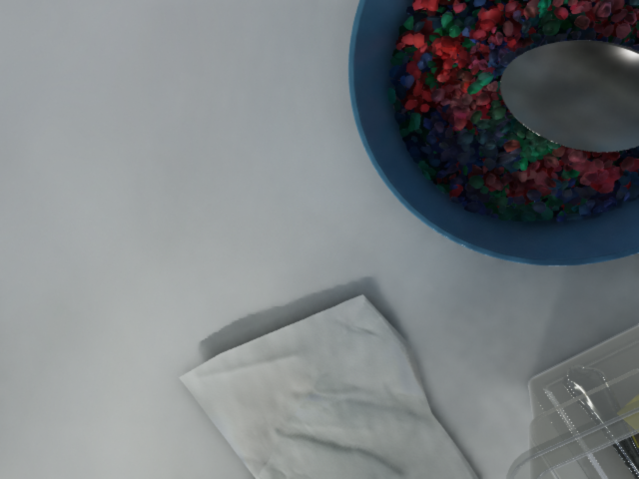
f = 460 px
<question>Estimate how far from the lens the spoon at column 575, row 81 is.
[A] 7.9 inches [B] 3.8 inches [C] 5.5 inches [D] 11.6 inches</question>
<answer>A</answer>
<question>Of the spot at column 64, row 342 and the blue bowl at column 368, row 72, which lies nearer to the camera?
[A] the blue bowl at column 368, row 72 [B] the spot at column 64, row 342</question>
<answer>A</answer>
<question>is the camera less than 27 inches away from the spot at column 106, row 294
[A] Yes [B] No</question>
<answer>A</answer>
